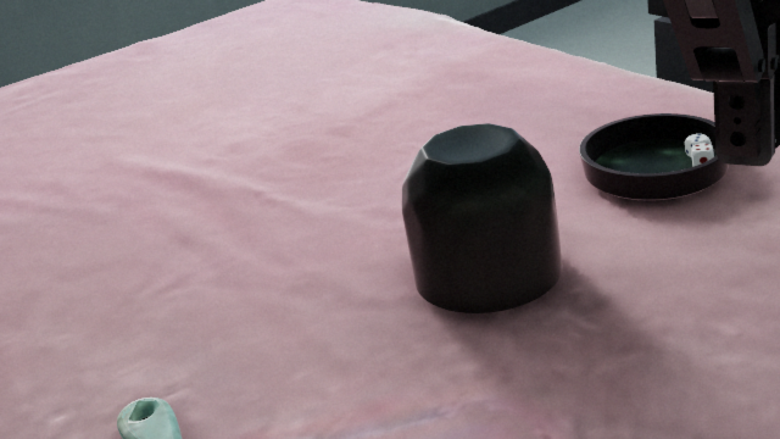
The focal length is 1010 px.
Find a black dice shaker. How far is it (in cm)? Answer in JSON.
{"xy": [475, 201], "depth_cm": 45.1}
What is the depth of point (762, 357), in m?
0.413
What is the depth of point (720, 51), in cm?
37.2
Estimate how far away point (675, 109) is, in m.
0.644
